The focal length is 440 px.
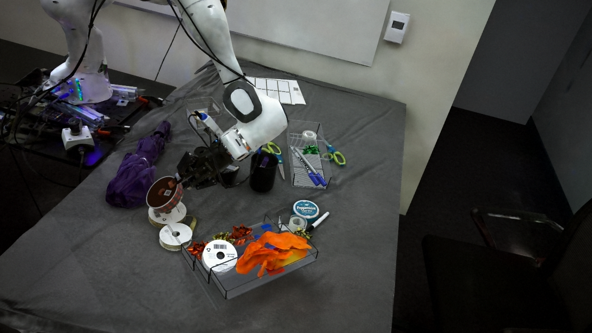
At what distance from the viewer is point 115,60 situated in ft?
7.612

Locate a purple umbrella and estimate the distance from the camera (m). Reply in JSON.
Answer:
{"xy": [133, 186], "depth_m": 1.198}

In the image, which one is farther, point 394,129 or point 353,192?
point 394,129

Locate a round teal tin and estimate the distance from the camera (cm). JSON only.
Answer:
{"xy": [301, 207], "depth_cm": 131.3}

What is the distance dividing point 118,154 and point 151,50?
1.014m

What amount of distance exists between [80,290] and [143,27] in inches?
61.04

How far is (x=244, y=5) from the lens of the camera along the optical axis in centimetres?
199.0

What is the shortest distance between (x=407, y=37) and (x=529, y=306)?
114.4 centimetres

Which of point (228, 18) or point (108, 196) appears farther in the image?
point (228, 18)

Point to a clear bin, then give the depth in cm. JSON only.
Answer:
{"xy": [212, 108], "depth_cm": 160.0}

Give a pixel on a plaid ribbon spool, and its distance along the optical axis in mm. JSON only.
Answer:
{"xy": [159, 196], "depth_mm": 1153}

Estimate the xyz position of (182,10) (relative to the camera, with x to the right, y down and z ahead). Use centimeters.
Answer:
(-29.1, -39.8, 113.4)

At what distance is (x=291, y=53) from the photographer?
206.0 cm

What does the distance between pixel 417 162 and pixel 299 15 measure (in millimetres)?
909

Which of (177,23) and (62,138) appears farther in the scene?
(177,23)

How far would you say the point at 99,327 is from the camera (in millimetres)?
929

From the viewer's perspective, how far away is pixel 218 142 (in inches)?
45.26

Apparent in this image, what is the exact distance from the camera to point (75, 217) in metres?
1.161

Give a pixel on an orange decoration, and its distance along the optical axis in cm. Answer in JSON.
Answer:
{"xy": [291, 254], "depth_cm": 99.1}

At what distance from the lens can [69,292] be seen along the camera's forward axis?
983 mm

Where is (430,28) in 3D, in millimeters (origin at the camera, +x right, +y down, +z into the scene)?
(561, -574, 1850)

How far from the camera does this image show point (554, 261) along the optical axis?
5.345ft
